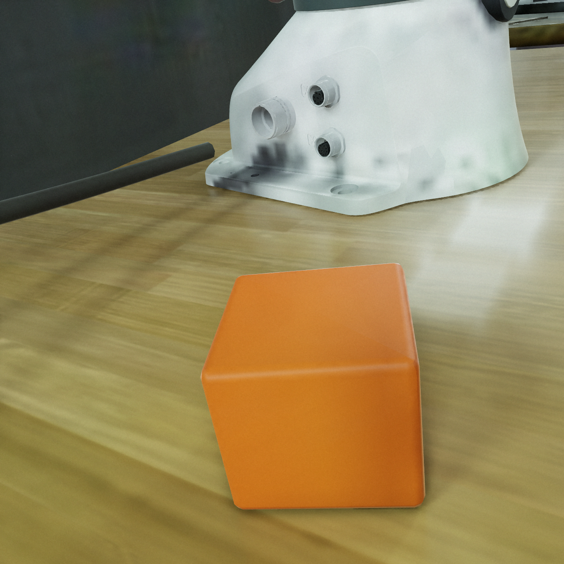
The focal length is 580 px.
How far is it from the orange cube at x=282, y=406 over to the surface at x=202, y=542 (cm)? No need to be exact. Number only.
5
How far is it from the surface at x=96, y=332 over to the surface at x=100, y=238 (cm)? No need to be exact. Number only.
12
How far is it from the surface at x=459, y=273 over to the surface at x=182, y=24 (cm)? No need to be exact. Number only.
51
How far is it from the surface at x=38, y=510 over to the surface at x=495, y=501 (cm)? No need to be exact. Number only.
13
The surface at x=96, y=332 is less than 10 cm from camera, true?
No.
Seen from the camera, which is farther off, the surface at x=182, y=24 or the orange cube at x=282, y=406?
surface at x=182, y=24
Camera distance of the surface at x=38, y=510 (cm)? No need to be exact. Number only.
17
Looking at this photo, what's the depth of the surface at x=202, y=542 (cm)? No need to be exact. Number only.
15
